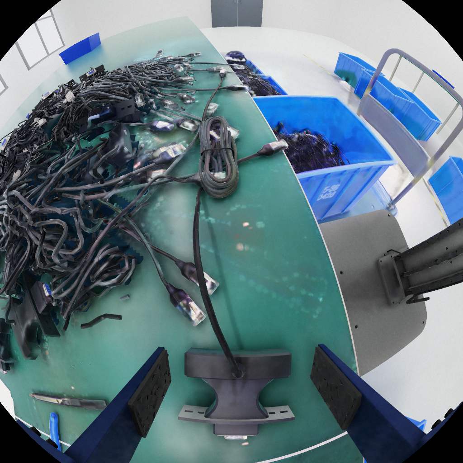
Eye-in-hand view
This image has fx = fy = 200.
### Next target the point at column 114, row 79: what gripper-frame move gets the fingertips there?
Options: left 20.1cm, up 34.2cm, forward 10.0cm | right 20.1cm, up 34.2cm, forward 10.0cm | left 20.1cm, down 34.2cm, forward 10.0cm | right 20.1cm, down 34.2cm, forward 10.0cm
left 20.1cm, up 34.2cm, forward 10.0cm

### Give the straight-line distance between the point at column 214, row 359 and the tool tip.
Options: 1.4cm | 0.8cm | 4.5cm | 2.5cm
2.5cm

### Work out how far left or right the point at column 106, row 403 is from the claw.
Options: right 12.0cm | left 12.0cm
left 12.0cm

### What's the forward offset of the point at column 106, row 403 from the fingertips along the tool axis?
1.3cm

